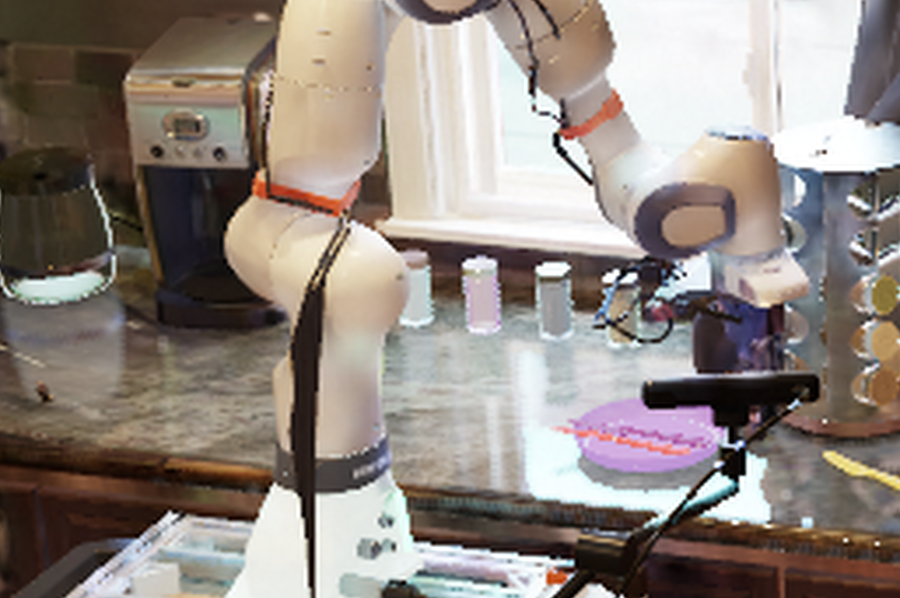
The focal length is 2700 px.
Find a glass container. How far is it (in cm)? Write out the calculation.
Position in the image: (47, 253)
Opposite edges: (33, 181), (33, 299)
Size in the image = 299 - 181 = 118 px
Physical size ~ 16.3 cm
Depth = focal length * physical size / size in the image = 2700 * 16.3 / 118 = 373.0 cm
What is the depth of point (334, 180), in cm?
272.7
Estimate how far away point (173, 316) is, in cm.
358.9
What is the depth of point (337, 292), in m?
2.667
